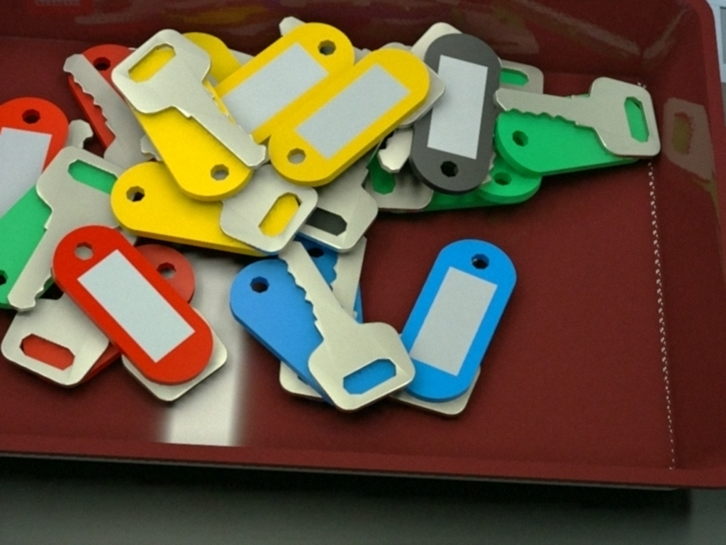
How far apart, point to point, are the spot at pixel <573, 48> and the key near <296, 312>?
=> 119mm
Taking depth into account, what's the distance between the spot at pixel <73, 8> and the spot at pixel <517, 282>?
=> 146mm
What is the direct line distance between the spot at pixel <276, 483> and the spot at pixel <547, 301>?
=> 89mm
How far is the spot at pixel <643, 476> from the spot at pixel <315, 328>?
=> 92mm
Tell me by how much the spot at pixel <573, 48> is farther from the camera than the spot at pixel <643, 476>.
=> 88mm
Find the distance between the key near <296, 312> and the camera.
=> 474mm
